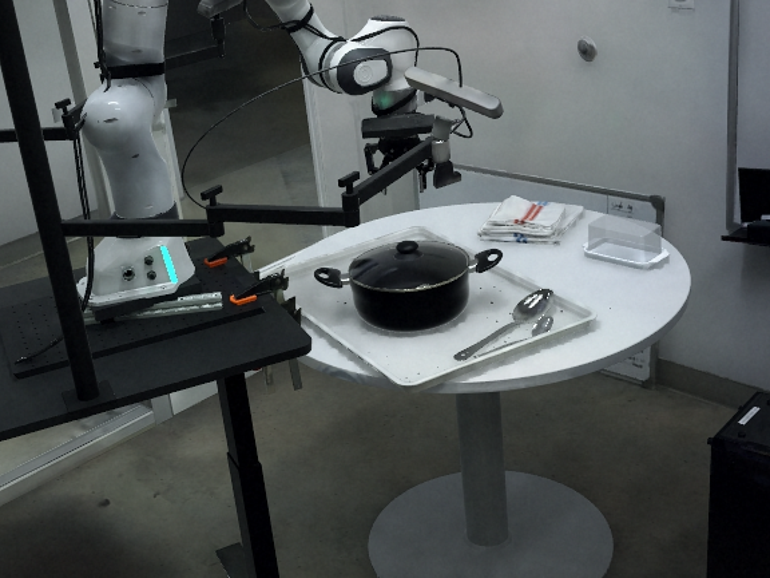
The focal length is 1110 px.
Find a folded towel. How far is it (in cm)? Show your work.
Pixel: (514, 220)
Edge pixels: (490, 213), (561, 217)
Size in pixels = sqrt((561 - 490)^2 + (217 - 213)^2) = 71 px
Real size ≈ 16.8 cm
Distance = focal length * real size / size in pixels = 1110 * 16.8 / 71 = 262.6 cm
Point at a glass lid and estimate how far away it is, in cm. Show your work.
Pixel: (391, 262)
Edge pixels: (348, 266), (468, 266)
Size in pixels = 468 - 348 = 120 px
Real size ≈ 24.6 cm
Distance = focal length * real size / size in pixels = 1110 * 24.6 / 120 = 227.6 cm
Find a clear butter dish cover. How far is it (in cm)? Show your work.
Pixel: (632, 245)
Edge pixels: (588, 231), (661, 245)
Size in pixels = sqrt((661 - 588)^2 + (245 - 231)^2) = 74 px
Real size ≈ 15.3 cm
Distance = focal length * real size / size in pixels = 1110 * 15.3 / 74 = 229.5 cm
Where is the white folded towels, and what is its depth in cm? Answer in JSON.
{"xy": [574, 214], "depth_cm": 260.4}
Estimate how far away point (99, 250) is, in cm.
204.8
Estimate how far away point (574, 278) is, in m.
2.339
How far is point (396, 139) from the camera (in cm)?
210.8
